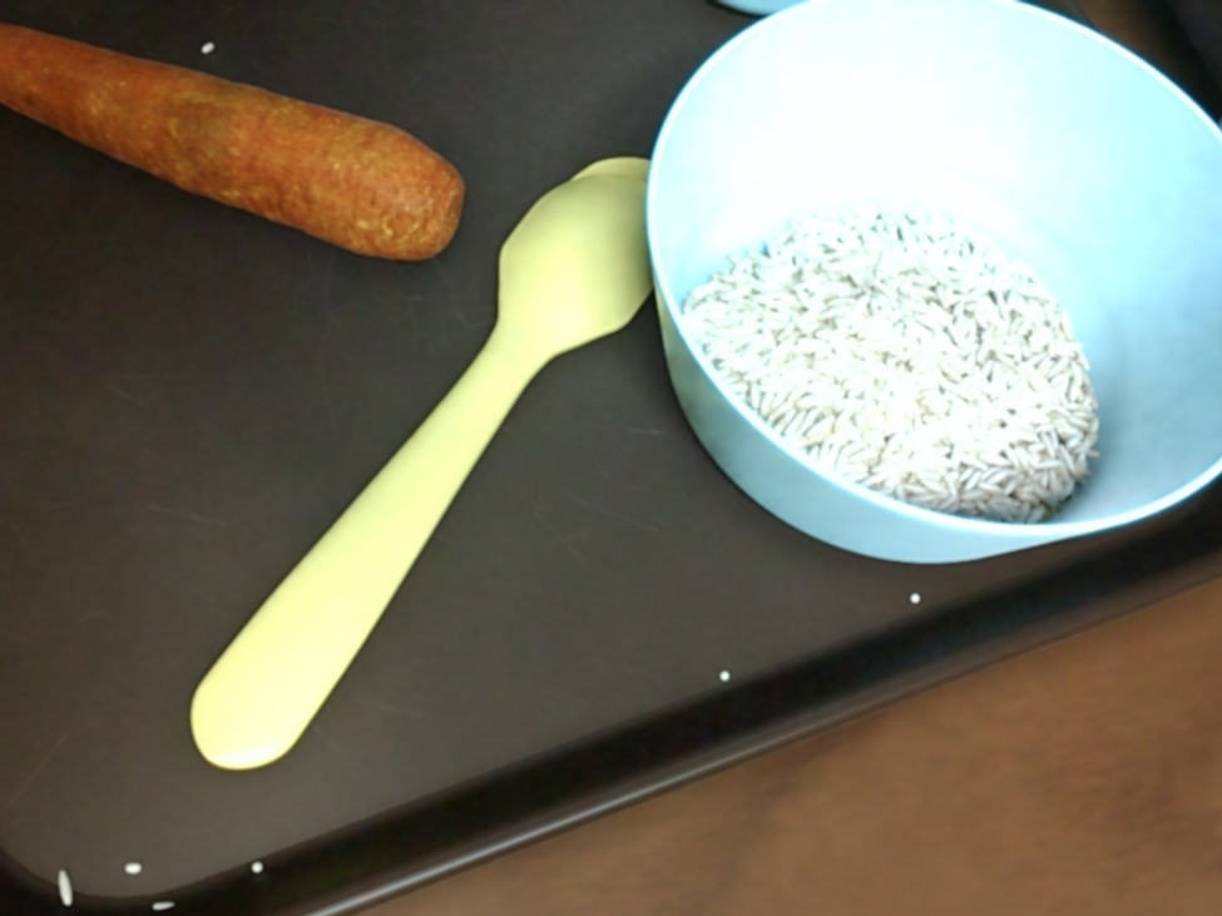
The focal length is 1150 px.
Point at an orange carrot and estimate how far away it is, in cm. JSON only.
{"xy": [267, 156], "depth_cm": 23.5}
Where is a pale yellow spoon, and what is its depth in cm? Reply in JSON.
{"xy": [287, 658], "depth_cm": 21.4}
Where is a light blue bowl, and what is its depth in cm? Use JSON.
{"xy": [1034, 107], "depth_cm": 24.5}
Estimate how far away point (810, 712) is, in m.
0.206
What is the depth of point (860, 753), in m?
0.224
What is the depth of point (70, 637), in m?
0.219
